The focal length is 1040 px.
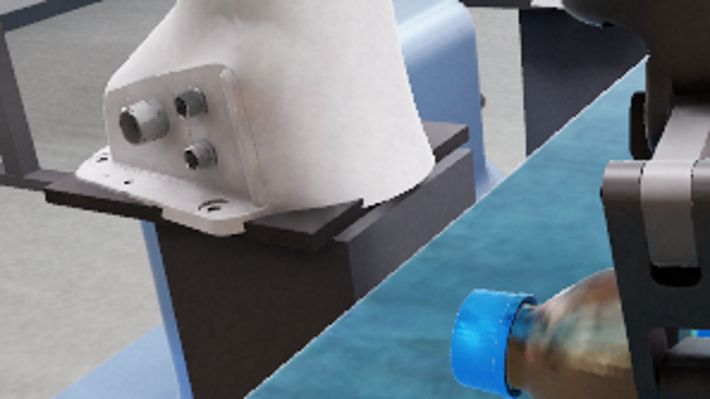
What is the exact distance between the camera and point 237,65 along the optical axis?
545 millimetres

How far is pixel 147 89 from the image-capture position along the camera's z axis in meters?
0.60

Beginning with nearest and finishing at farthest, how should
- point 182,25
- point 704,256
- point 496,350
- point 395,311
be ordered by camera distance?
point 704,256 < point 496,350 < point 395,311 < point 182,25

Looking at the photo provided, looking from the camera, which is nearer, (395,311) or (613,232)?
(613,232)

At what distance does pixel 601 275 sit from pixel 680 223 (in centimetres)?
9.3

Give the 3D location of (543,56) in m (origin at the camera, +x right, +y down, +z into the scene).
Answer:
(0.181, -0.137, 0.999)

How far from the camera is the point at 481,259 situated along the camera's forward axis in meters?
0.50

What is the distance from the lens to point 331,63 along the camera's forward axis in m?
0.55

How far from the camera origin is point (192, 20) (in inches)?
22.38

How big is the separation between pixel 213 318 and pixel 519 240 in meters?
0.21

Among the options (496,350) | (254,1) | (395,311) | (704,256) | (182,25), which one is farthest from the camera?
(182,25)

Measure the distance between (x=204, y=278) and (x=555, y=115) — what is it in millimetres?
504

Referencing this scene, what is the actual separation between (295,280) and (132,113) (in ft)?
0.42

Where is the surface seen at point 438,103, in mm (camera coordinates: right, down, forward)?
(70, -80, 871)

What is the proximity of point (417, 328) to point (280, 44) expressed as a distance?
179 millimetres

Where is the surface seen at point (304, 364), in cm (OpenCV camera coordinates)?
(-2.1, 6.8, 43.3)

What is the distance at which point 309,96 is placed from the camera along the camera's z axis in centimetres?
55.4

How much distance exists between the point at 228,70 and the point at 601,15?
0.35 m

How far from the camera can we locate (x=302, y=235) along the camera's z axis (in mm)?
539

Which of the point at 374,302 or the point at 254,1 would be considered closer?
the point at 374,302

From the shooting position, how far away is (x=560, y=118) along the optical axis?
1.01m

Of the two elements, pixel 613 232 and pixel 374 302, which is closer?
pixel 613 232

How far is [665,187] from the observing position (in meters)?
0.19
